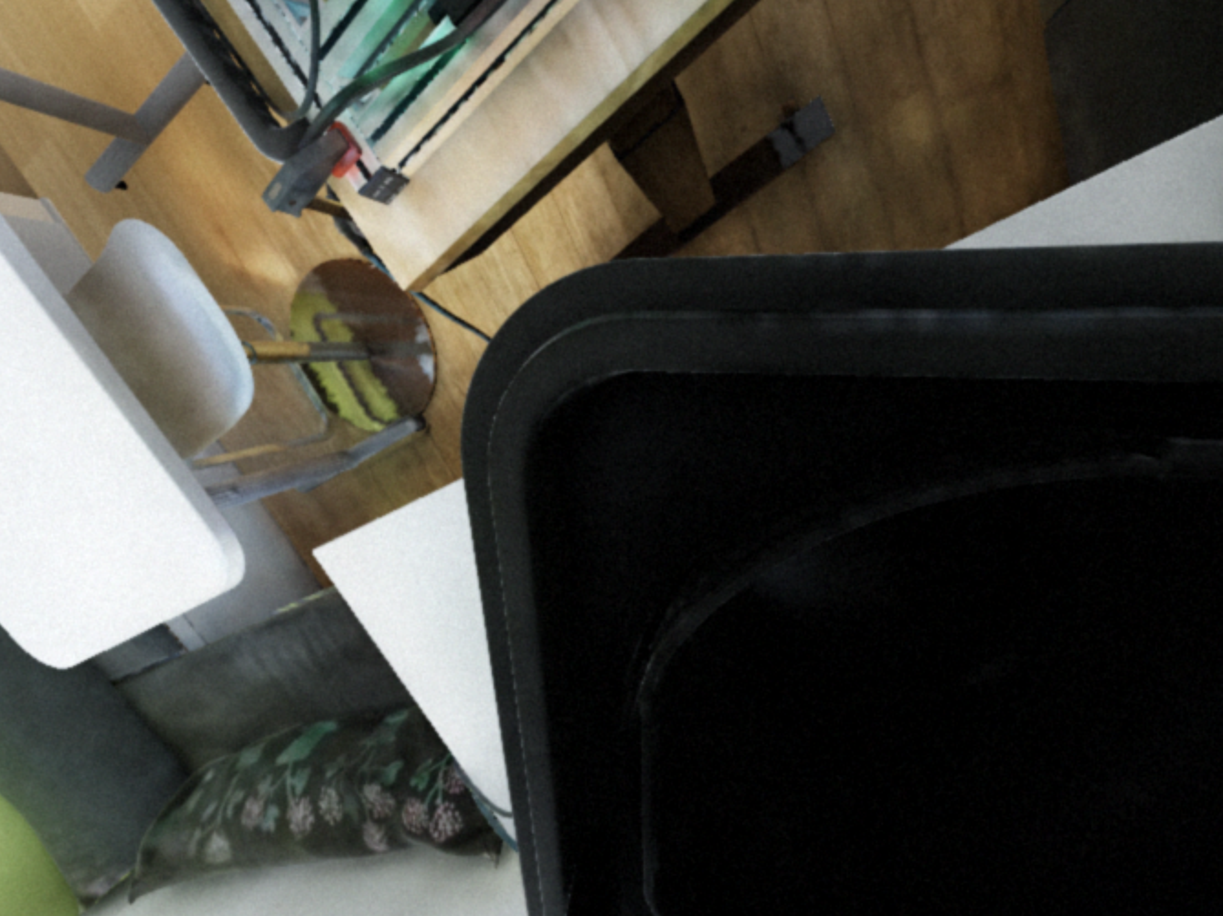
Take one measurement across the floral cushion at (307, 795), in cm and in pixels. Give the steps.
Actual size: about 33.8 cm
Edge pixels: (300, 722), (314, 862)
Size in pixels = sqrt((314 - 300)^2 + (862 - 722)^2) = 141 px
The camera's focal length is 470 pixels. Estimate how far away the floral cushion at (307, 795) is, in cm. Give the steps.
Depth = focal length * actual size / size in pixels = 470 * 33.8 / 141 = 112.7 cm
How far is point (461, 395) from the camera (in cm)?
141.8
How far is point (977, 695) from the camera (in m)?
0.167
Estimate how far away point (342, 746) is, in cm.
109.7
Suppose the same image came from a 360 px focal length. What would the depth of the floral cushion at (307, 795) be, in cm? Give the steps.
Depth = focal length * actual size / size in pixels = 360 * 33.8 / 141 = 86.3 cm
